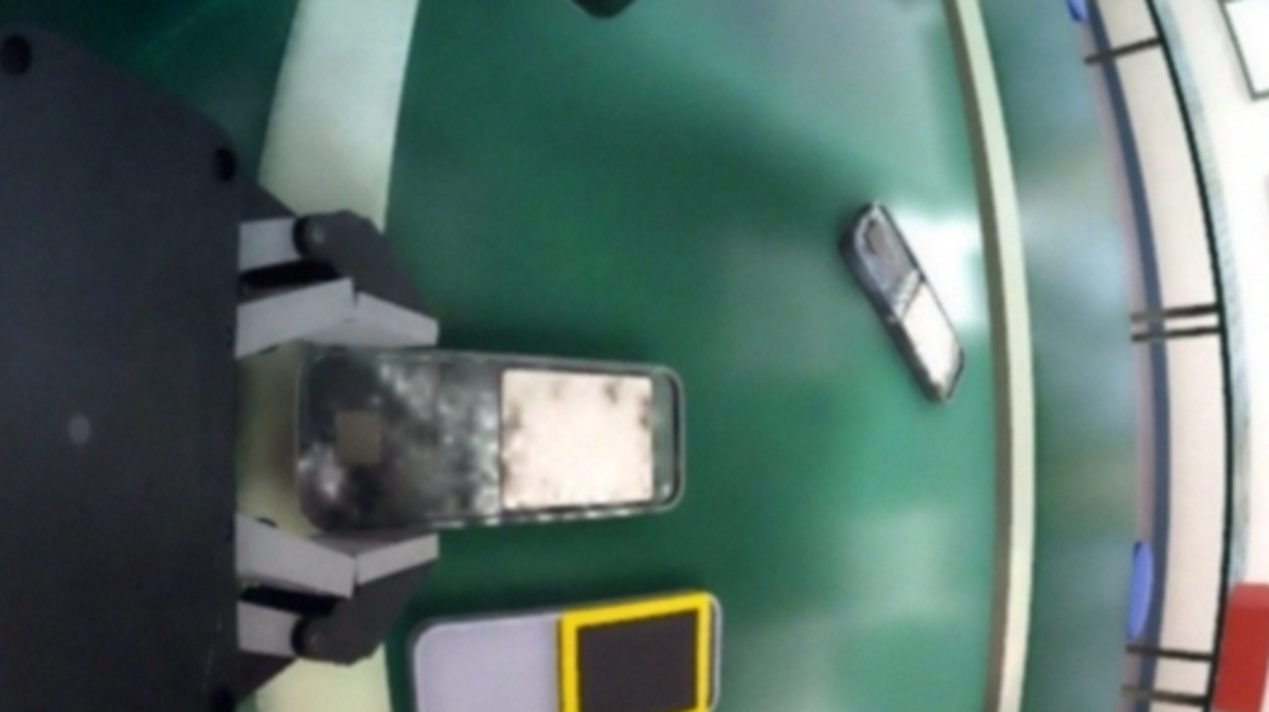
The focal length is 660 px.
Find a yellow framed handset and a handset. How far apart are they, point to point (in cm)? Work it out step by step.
Yellow framed handset: at (454, 664), depth ≈ 17.8 cm
Handset: at (383, 434), depth ≈ 15.9 cm
Offset across the image ≈ 7.0 cm
Depth offset = 17.8 - 15.9 = 1.9 cm
Total distance = sqrt(offset across the image^2 + depth offset^2) = sqrt(7.0^2 + 1.9^2) = 7.3 cm
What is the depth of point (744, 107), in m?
0.276
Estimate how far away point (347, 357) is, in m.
0.154
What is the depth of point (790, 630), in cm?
27.8
